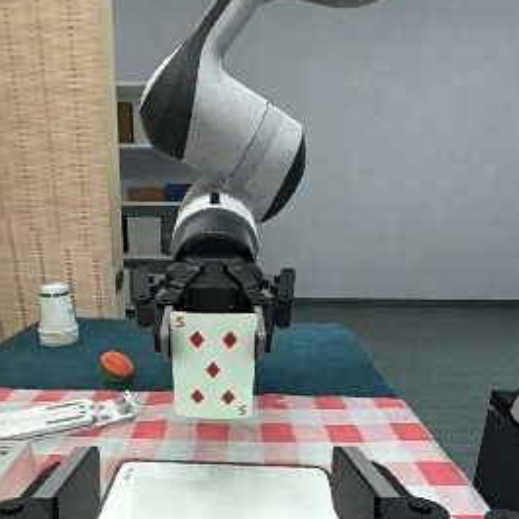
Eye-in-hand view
### From where the fingers are now, what move reaches the playing card at 208,353? Give all three directions. (Unit: cm)
left 0.5 cm, up 1.7 cm, forward 14.2 cm

### How far to the left or right of where the gripper is pointing is point 206,320 in cm?
left 0.6 cm

### Is point 230,173 inside 80 cm of the manipulator's finger tips?
yep

### In this wrist-cam shot, is point 55,435 right of the fingers?
nope

